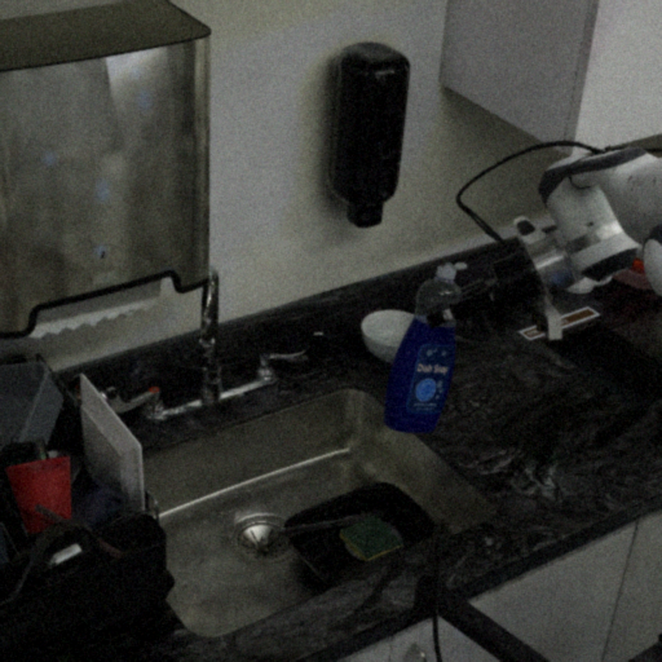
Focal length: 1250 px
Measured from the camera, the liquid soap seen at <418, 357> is 1.90 metres away.
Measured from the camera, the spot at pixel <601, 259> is 1.76 metres away.
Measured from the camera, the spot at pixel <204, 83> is 1.60 metres away.
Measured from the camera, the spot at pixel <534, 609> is 1.92 metres away.
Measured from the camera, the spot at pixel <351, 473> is 2.16 metres away.
